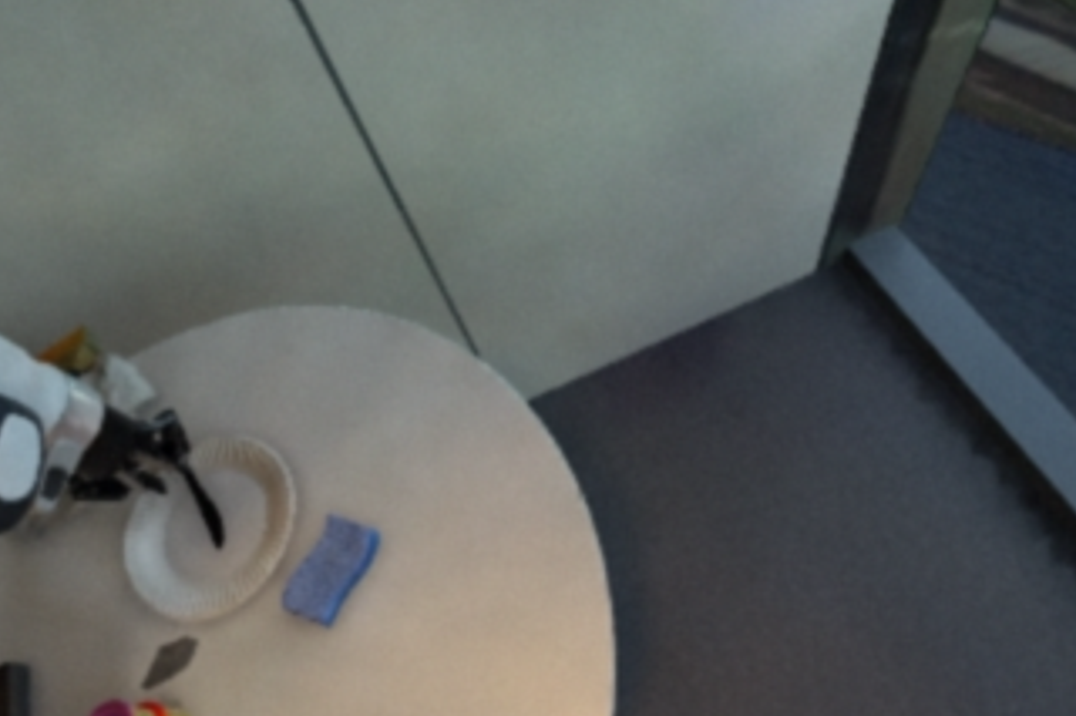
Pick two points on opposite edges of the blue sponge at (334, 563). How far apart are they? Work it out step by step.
Actual size ≈ 11.3 cm
Endpoints: (302, 616), (358, 524)
Apparent size = sqrt((358 - 302)^2 + (616 - 524)^2) = 108 px
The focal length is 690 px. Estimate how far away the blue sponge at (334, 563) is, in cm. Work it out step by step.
Depth = focal length * actual size / apparent size = 690 * 11.3 / 108 = 72.2 cm
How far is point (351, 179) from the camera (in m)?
1.173
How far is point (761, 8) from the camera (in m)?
1.185
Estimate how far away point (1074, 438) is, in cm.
160.9
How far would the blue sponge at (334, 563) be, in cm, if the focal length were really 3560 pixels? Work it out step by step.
Depth = focal length * actual size / apparent size = 3560 * 11.3 / 108 = 372.5 cm
